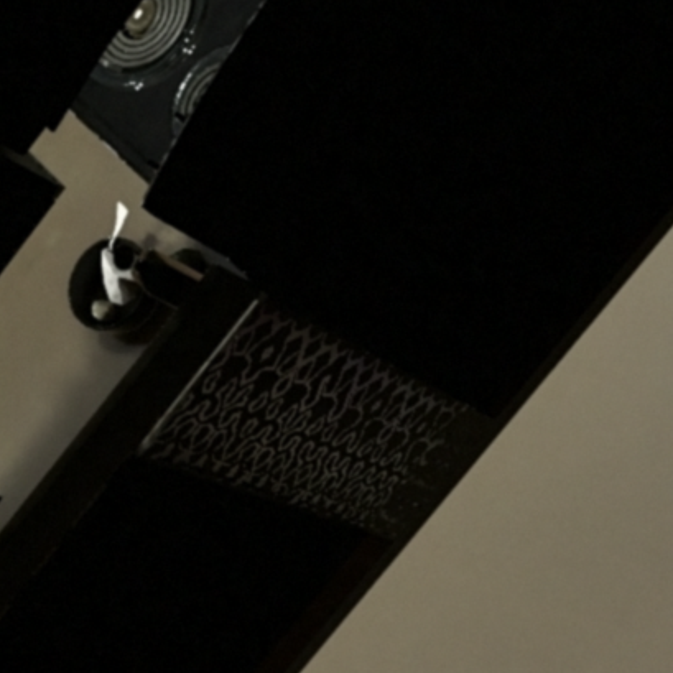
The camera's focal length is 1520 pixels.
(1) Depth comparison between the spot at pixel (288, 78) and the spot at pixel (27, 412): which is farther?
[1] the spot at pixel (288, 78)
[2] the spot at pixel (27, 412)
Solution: 2
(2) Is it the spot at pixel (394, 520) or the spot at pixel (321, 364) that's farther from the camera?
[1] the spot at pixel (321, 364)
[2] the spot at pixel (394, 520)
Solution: 2
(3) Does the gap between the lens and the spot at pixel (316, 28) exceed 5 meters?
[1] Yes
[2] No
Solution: 2
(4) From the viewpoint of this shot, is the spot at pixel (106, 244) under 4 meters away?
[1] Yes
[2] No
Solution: 1
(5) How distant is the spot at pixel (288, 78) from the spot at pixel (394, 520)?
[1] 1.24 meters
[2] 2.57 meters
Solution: 1
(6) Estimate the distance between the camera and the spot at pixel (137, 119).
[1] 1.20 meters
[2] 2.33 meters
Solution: 2
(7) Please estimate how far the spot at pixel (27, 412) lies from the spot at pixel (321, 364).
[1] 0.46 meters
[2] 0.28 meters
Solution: 1
